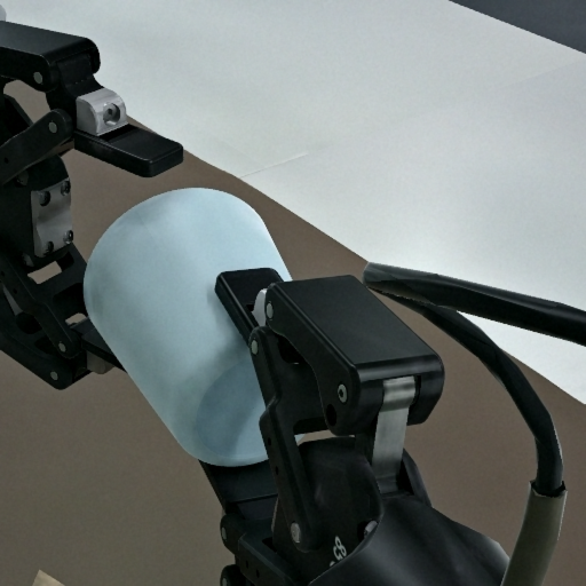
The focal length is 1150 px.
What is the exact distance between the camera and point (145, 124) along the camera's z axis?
1162 millimetres

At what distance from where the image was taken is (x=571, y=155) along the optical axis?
3.815ft

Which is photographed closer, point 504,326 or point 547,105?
point 504,326

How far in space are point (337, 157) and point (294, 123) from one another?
95 millimetres

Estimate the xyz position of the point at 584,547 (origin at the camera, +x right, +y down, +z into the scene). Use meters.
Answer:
(0.181, 0.159, 0.714)

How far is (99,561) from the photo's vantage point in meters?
0.675

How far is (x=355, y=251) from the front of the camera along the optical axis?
0.979 metres

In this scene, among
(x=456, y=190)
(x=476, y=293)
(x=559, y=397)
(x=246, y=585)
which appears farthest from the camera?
(x=456, y=190)

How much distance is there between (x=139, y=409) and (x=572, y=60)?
84.7 centimetres

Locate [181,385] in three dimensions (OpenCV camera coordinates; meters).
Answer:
(-0.036, 0.030, 0.367)

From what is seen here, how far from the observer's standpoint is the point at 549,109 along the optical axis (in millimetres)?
1251

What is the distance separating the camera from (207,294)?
37.9 centimetres

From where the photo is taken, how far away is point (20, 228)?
466mm

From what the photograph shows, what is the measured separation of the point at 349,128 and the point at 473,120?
134 millimetres

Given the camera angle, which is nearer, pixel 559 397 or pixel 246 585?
pixel 246 585

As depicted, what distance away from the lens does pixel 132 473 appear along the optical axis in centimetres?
73.9

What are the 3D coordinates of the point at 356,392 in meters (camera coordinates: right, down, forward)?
(0.016, 0.025, 0.285)

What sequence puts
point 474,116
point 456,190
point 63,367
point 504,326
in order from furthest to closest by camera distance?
point 474,116 → point 456,190 → point 504,326 → point 63,367

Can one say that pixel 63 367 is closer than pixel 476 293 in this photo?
No

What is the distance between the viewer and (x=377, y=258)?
3.191 ft

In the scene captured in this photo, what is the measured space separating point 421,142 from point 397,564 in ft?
2.997

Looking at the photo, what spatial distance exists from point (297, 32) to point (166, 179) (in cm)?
43.8

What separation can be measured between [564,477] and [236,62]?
72.3 cm
